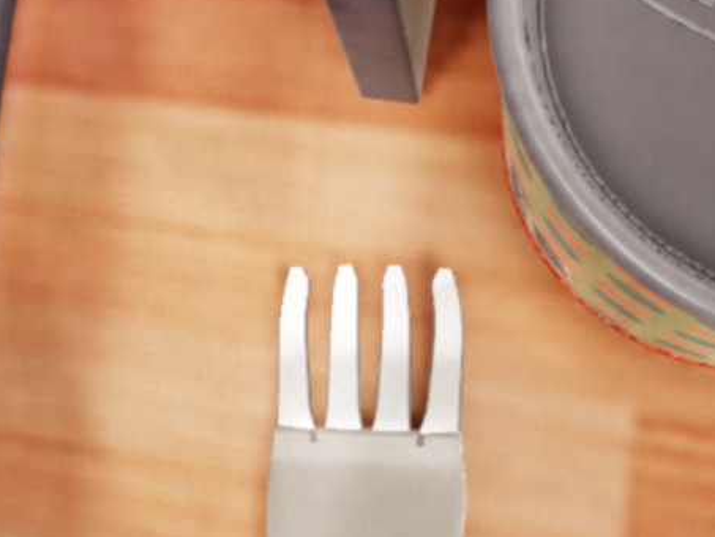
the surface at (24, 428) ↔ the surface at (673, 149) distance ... 4.0 in
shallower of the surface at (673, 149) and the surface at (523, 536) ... the surface at (673, 149)
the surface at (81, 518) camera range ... 6.8 in
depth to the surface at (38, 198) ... 7.1 in
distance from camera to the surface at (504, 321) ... 6.7 in
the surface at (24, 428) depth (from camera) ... 6.9 in
